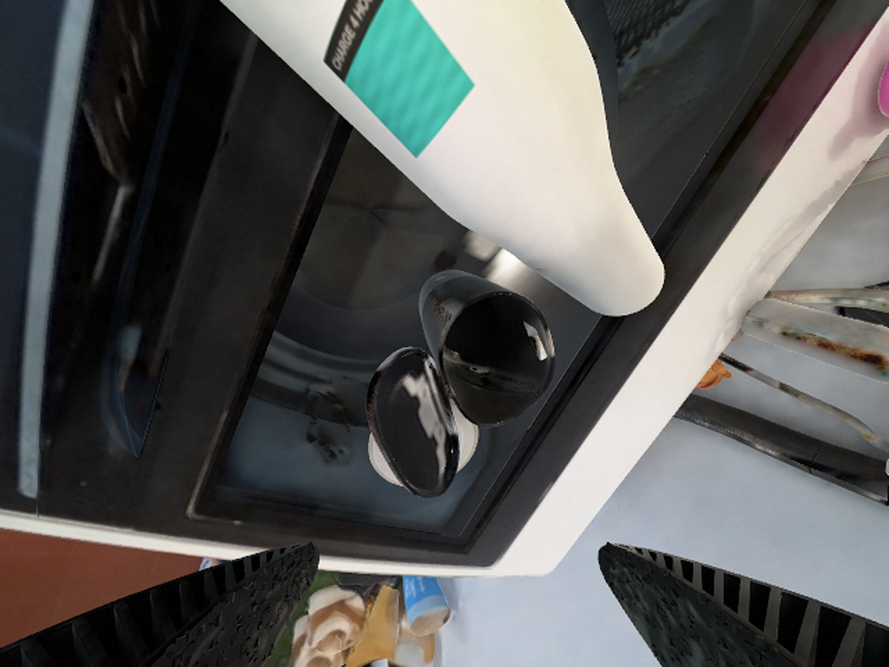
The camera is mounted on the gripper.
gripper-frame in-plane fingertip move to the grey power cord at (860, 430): 0.342 m to the right and 0.035 m down.
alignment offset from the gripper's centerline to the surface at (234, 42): 0.101 m to the left and 0.186 m up.
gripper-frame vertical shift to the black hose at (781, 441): 0.078 m down.
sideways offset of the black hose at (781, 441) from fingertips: 0.364 m to the right.
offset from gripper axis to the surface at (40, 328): 0.199 m to the left and 0.054 m up.
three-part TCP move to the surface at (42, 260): 0.187 m to the left, 0.085 m up and 0.041 m forward.
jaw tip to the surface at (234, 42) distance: 0.217 m.
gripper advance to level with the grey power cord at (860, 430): 0.139 m.
